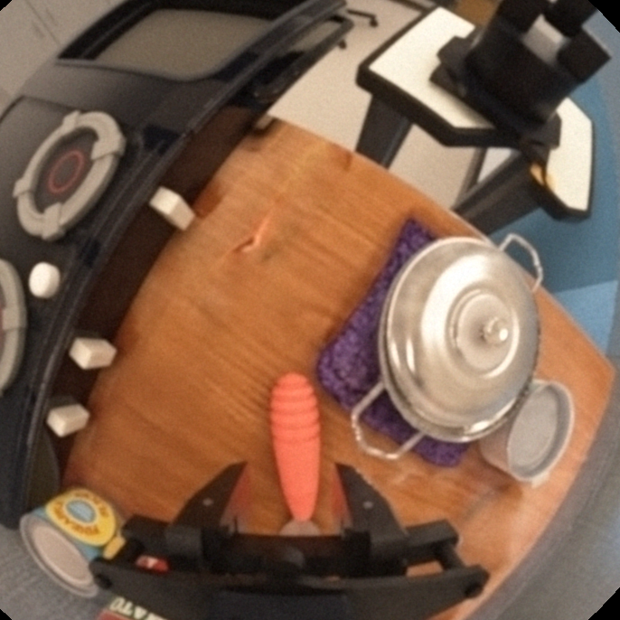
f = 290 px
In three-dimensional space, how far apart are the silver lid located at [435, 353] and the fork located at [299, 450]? 80 mm
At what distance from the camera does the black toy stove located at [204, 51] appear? 166 mm
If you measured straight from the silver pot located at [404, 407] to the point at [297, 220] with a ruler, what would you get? 117 mm
